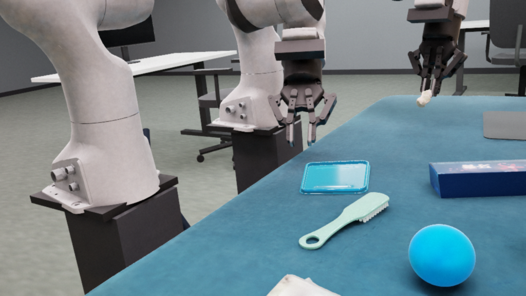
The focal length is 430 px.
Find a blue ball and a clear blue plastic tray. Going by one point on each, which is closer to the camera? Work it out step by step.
Blue ball: pixel (455, 255), depth ~ 41.9 cm
Clear blue plastic tray: pixel (339, 175), depth ~ 76.1 cm
Depths: 41.9 < 76.1
Closer to the camera: blue ball
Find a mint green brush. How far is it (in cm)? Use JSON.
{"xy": [377, 203], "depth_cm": 61.2}
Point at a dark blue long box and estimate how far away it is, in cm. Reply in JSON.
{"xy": [506, 178], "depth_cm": 62.6}
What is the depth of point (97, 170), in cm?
69.5
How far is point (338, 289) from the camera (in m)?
0.461
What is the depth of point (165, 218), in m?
0.776
